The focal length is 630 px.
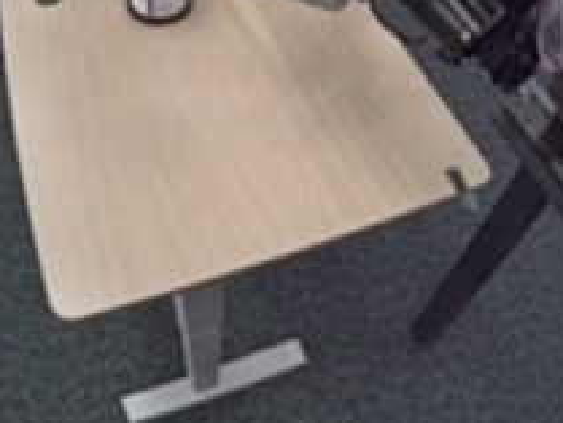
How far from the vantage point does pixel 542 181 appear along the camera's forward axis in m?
0.85

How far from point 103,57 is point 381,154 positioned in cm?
42.8

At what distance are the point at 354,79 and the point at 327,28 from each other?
0.12 m

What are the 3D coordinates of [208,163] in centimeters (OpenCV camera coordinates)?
(-9.4, -6.1, 81.6)

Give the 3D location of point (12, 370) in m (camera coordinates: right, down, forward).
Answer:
(-0.612, 0.376, 1.337)

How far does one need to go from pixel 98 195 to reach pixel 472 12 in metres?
0.50

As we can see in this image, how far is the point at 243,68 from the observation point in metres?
0.91

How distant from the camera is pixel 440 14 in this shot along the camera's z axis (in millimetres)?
511

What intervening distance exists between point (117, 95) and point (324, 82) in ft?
0.99

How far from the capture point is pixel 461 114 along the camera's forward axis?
1.88 metres

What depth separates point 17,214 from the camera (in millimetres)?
1545

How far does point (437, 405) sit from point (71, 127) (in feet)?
3.35

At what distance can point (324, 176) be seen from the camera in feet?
2.70

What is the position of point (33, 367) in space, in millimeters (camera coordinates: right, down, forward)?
(-562, 367, 1348)

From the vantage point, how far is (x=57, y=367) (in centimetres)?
135.7

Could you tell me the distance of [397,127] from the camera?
88.0cm

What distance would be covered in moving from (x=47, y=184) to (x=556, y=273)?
4.415 ft

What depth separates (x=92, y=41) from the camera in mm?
907
